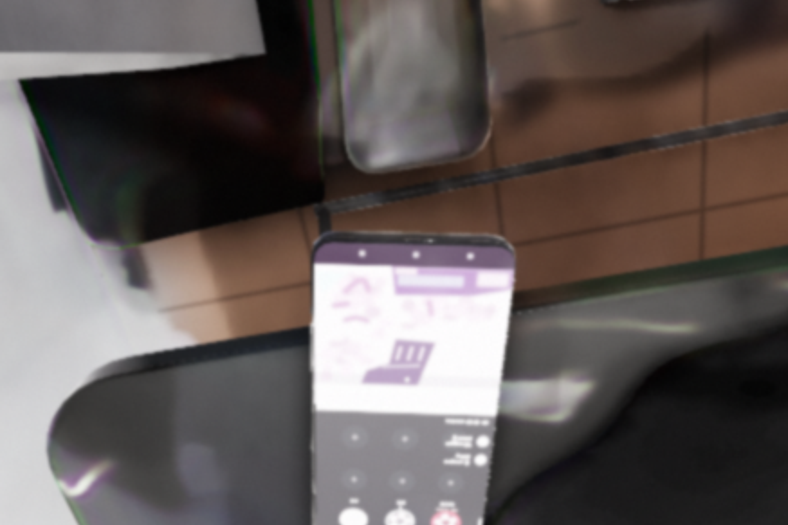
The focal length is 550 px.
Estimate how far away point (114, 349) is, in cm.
90.2
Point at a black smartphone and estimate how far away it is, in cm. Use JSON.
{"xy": [383, 480], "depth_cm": 22.5}
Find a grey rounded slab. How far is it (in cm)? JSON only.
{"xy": [426, 80], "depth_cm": 67.7}
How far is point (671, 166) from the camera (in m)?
0.821
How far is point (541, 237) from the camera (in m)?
0.867
